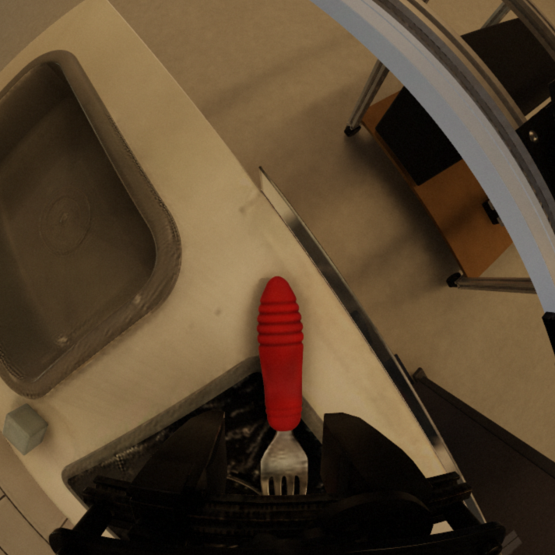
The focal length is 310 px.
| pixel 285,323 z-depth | 14.7 cm |
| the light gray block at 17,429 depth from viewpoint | 13.6 cm |
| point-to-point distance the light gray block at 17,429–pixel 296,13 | 107.3 cm |
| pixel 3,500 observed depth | 12.0 cm |
